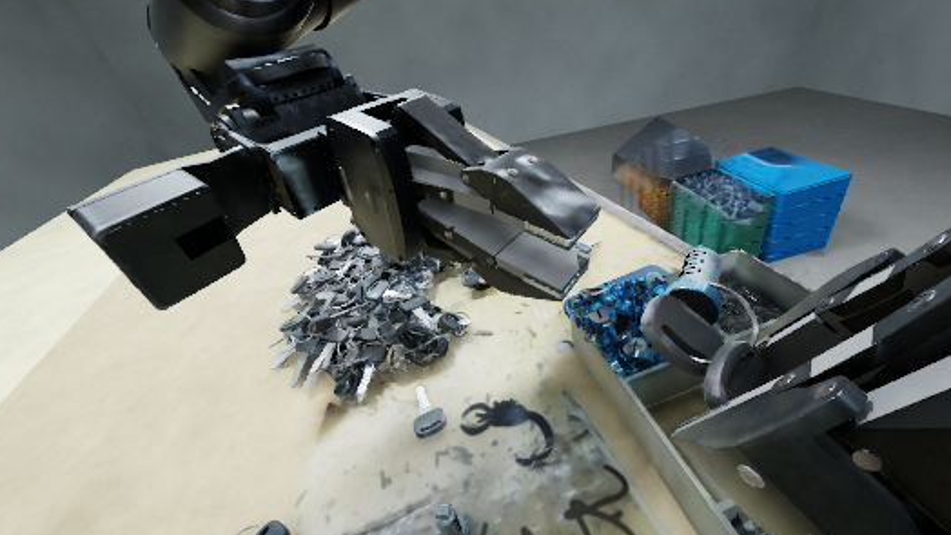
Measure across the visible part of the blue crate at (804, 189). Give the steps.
Real size ≈ 48.0 cm
Edges: (778, 148), (807, 251)
Size in pixels = √((807 - 778)² + (251 - 148)²) = 107 px
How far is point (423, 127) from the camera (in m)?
0.169
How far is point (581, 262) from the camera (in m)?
0.176
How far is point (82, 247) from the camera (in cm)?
81.0
